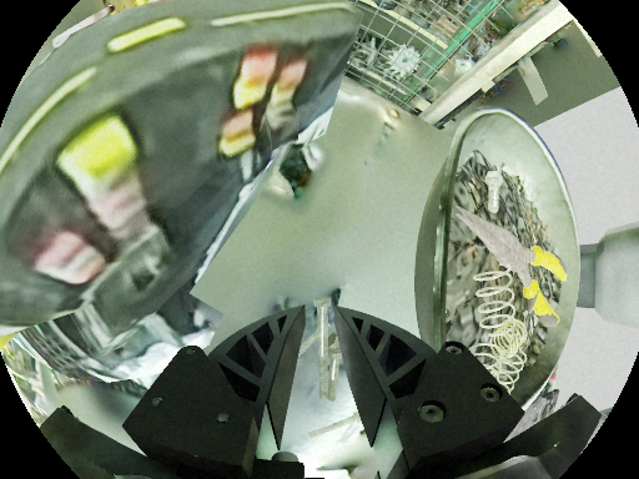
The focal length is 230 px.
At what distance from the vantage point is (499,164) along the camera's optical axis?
6.59 inches

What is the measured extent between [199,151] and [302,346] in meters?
0.111

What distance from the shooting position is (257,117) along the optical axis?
6.8 cm

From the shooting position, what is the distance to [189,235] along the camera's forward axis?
0.073 metres

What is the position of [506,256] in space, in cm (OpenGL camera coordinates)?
(12.1, -1.1, -11.7)

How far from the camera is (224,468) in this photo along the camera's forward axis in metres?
0.022

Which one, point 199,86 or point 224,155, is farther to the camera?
point 224,155

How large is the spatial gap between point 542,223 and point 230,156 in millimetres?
293

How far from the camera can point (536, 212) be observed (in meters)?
0.175

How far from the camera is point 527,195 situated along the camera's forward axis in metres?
0.177

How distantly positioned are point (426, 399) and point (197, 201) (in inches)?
3.31

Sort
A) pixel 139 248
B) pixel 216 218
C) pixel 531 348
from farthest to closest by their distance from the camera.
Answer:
pixel 531 348 → pixel 216 218 → pixel 139 248

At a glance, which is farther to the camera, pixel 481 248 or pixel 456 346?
pixel 481 248

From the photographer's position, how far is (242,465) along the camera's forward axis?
0.023 metres

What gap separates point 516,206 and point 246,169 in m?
0.217

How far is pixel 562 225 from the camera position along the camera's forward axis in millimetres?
158

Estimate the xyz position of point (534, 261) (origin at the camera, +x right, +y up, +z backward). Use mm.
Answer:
(171, -17, -129)
